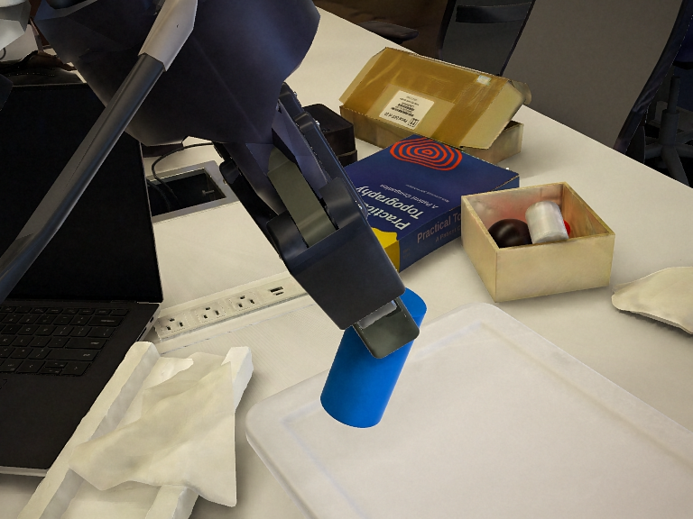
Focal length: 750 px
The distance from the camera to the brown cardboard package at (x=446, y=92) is 41.4 in.
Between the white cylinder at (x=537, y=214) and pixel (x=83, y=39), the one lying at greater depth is the white cylinder at (x=537, y=214).
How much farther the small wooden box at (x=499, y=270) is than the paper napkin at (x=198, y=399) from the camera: 5.4 in.
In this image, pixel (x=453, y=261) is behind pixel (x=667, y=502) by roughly 17.6 in.
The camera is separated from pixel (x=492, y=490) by 15.7 in.
